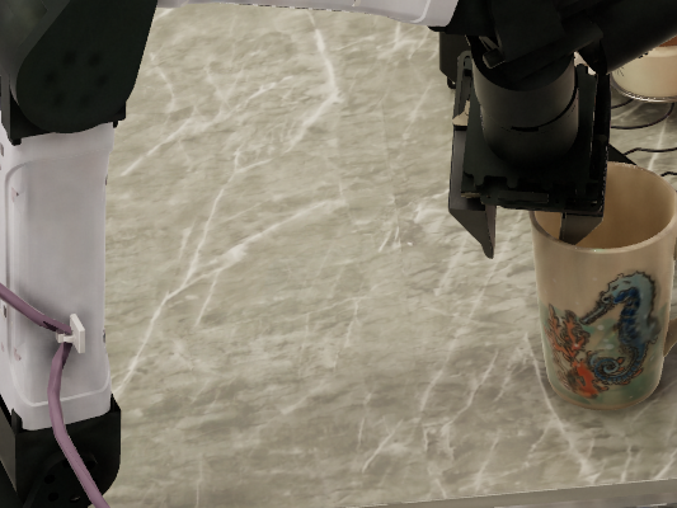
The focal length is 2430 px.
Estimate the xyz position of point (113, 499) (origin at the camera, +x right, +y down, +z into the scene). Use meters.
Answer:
(-0.140, 0.154, 1.515)

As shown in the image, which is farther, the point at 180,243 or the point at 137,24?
the point at 180,243

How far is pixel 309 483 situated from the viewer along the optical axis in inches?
59.65

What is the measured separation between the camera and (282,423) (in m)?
1.56

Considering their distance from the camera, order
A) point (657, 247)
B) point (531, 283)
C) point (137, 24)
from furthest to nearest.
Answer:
point (531, 283)
point (657, 247)
point (137, 24)

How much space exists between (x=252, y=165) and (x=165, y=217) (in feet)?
0.27

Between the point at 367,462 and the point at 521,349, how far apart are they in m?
0.14

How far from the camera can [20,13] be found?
3.922 ft

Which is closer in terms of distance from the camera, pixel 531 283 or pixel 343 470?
pixel 343 470

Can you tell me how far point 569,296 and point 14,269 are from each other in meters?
0.38

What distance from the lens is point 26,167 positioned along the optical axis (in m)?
1.23

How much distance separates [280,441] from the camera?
5.075 feet

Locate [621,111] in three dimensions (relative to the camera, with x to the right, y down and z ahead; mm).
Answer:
(210, -106, 1804)

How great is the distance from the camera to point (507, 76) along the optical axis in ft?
4.39

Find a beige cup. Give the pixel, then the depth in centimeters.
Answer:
[603,321], 149.3 centimeters

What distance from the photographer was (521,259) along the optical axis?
1.67m

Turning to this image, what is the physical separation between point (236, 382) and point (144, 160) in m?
0.26

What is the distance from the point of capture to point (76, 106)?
3.949ft
